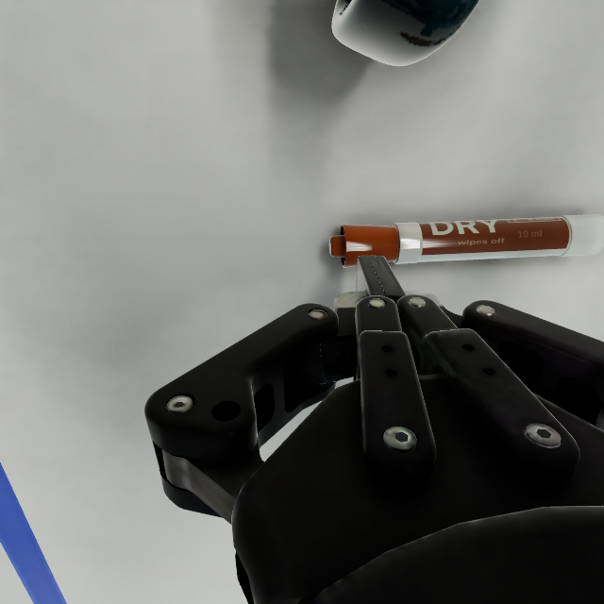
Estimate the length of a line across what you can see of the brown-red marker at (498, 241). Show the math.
True span ~ 1.7 cm
Opposite edges: (497, 220), (499, 258)
Apparent span = sqrt((499 - 497)**2 + (258 - 220)**2) = 38 px
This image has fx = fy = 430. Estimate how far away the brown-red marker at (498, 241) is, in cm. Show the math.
Depth = focal length * true span / apparent span = 430 * 1.7 / 38 = 19.2 cm
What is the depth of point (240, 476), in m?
0.083
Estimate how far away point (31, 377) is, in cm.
22.6
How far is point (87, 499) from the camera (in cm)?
27.2
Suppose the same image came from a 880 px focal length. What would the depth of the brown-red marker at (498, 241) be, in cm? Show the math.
Depth = focal length * true span / apparent span = 880 * 1.7 / 38 = 39.4 cm
